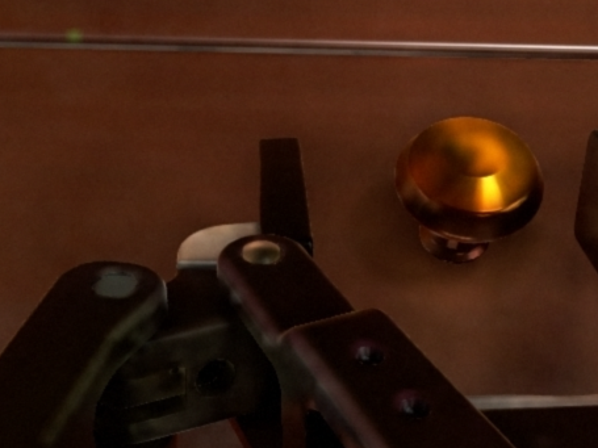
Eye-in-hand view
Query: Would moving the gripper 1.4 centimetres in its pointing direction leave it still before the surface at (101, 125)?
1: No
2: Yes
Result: 2
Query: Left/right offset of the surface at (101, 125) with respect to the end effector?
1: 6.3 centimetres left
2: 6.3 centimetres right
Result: 1
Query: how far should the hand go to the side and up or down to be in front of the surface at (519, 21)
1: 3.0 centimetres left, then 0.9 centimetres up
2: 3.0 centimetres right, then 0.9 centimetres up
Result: 2
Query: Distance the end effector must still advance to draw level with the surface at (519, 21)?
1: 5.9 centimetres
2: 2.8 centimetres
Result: 1
